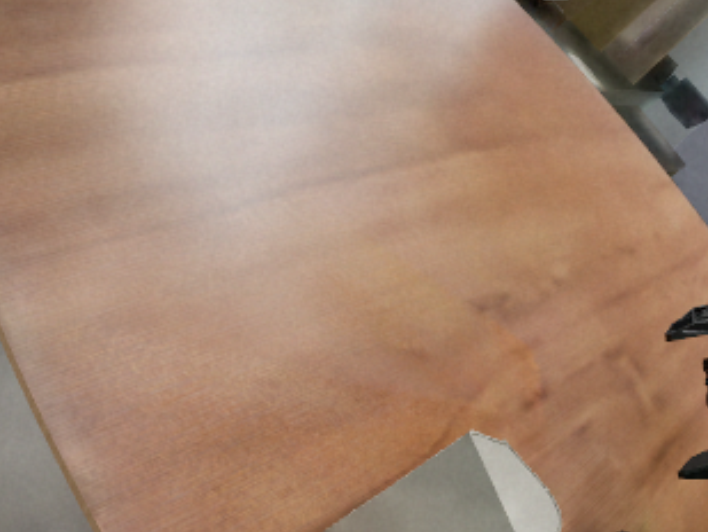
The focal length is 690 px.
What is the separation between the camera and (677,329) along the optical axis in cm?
39.8

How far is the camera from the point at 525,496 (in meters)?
0.296

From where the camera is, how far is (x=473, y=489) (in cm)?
30.1

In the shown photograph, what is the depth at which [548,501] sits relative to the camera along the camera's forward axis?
301 mm

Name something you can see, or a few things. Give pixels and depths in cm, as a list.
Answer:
- pale grey oblong block (408, 526): 34.1 cm

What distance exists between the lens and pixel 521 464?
0.307 meters

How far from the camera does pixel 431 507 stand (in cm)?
32.6

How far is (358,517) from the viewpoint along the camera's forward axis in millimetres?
379
